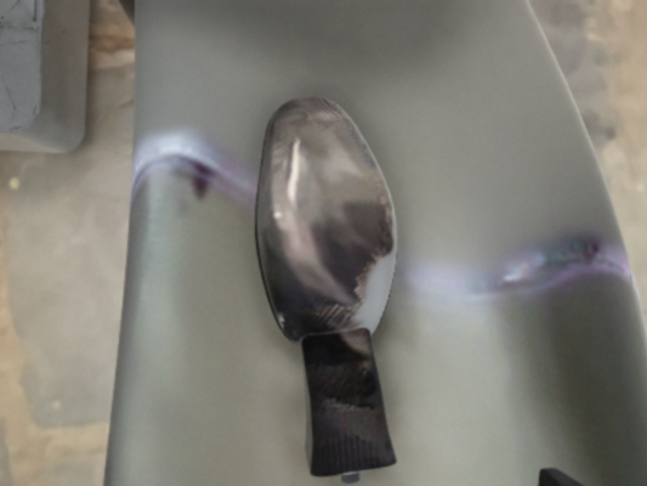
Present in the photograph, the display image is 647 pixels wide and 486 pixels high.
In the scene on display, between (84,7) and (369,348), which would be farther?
(84,7)

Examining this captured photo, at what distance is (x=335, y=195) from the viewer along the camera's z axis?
187mm

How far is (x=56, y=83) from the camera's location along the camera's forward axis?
0.920m

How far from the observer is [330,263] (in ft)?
0.621

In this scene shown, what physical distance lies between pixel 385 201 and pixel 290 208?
37mm

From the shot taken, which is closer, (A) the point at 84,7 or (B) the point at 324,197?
(B) the point at 324,197

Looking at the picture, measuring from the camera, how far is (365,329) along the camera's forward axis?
205mm

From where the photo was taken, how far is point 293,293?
194 millimetres

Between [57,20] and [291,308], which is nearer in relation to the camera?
[291,308]

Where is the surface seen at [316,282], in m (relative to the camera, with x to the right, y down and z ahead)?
(-0.003, 0.015, 0.191)

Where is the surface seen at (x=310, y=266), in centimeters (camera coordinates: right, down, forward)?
(-0.5, 0.9, 18.9)

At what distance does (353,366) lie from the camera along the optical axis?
7.71 inches

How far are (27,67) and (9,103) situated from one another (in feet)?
0.229

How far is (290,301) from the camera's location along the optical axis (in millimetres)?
196

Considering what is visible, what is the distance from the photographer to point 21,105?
2.831 ft

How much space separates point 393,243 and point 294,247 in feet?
0.132

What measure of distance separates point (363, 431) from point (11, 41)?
962 mm

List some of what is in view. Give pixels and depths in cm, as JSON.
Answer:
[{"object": "glossy motorcycle accessory", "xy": [317, 230], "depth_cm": 18.6}]
